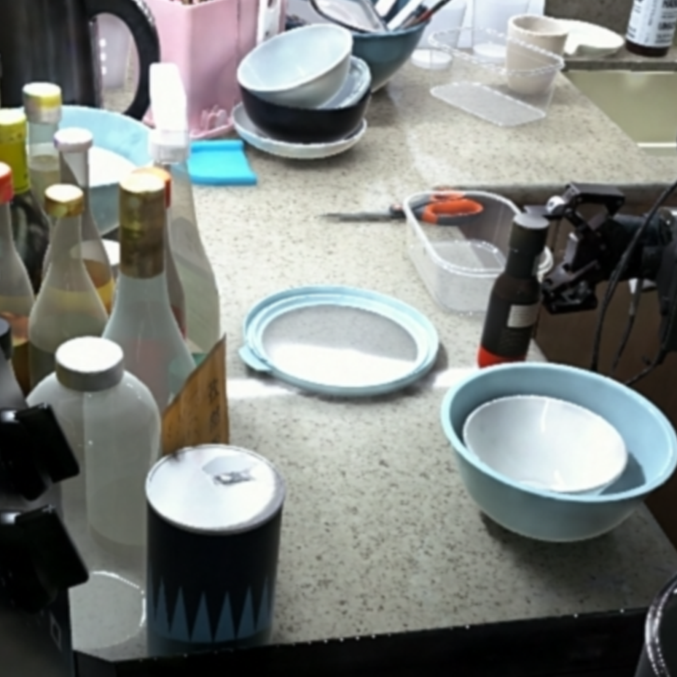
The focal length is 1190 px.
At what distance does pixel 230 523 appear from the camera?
27.85 inches

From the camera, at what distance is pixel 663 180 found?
62.28 inches

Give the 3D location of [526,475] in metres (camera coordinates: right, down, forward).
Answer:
(0.156, 0.114, 0.986)

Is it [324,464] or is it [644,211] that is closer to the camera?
[324,464]

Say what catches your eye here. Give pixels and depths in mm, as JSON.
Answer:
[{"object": "pale blue bowl", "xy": [313, 50], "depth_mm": 1578}, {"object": "dark blue can", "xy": [193, 493], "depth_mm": 728}]

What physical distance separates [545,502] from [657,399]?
1.000 m

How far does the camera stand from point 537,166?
158.6cm

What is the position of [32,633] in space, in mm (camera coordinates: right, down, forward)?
(-122, 117, 467)

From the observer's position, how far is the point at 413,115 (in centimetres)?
170.6

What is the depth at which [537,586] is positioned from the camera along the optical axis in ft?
2.909

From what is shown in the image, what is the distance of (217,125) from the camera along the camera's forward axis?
5.168 feet

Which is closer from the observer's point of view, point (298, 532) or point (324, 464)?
point (298, 532)

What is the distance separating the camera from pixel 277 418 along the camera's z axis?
104.4 centimetres

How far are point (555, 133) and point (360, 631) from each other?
1.038m

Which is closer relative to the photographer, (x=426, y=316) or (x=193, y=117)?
(x=426, y=316)

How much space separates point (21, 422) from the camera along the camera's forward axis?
52.6 centimetres

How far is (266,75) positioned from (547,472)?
78.9 cm

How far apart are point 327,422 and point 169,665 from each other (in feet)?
1.190
